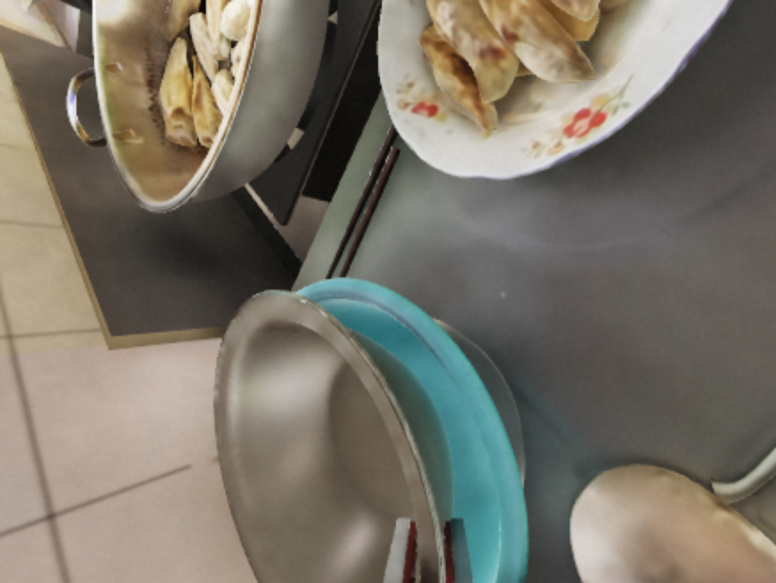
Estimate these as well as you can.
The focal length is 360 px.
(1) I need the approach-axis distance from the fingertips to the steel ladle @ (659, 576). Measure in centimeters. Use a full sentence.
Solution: To be level with the steel ladle @ (659, 576), the gripper must still advance 4.2 cm.
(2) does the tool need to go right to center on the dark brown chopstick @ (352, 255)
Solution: no
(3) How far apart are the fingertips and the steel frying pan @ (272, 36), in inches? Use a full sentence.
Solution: From the fingertips, the distance to the steel frying pan @ (272, 36) comes to 12.0 in.
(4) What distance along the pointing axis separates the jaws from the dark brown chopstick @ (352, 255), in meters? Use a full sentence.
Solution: For the fingertips to be even with the dark brown chopstick @ (352, 255), the arm must advance 0.186 m.
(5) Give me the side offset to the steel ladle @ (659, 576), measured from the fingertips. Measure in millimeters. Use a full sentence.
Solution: Taken left-right from the claw, the steel ladle @ (659, 576) is located 123 mm right.
